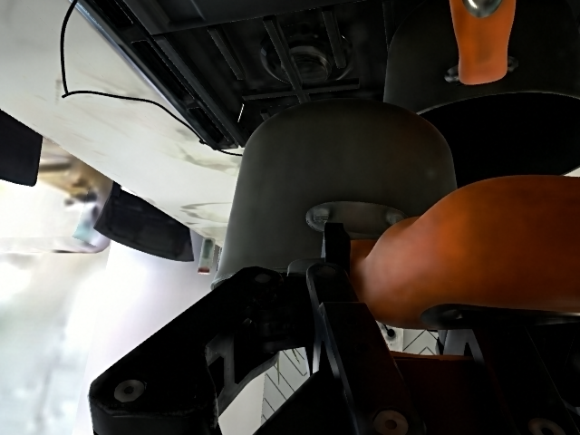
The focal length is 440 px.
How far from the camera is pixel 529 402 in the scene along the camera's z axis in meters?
0.078

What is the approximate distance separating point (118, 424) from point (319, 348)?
4.6 centimetres

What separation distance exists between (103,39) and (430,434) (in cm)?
57.6

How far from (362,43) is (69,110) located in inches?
18.32

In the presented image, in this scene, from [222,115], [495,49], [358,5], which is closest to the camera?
[495,49]

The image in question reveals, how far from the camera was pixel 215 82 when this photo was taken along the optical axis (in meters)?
0.609

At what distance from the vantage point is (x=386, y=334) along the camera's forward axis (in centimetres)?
164.3

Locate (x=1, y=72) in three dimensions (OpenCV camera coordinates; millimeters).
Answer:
(-400, -201, 615)

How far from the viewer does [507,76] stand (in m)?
0.321

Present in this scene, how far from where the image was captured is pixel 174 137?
759mm

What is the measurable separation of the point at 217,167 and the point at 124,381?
798mm

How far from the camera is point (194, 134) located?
0.745 m

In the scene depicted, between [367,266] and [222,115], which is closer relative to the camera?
[367,266]

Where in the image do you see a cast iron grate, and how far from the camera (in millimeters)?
(284, 46), 477 millimeters

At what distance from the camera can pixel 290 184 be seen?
0.803 ft

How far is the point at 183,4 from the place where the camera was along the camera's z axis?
17.19 inches

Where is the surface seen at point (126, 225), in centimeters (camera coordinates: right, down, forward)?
(-46.7, 2.2, 126.4)

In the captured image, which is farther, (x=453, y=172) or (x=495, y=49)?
(x=453, y=172)
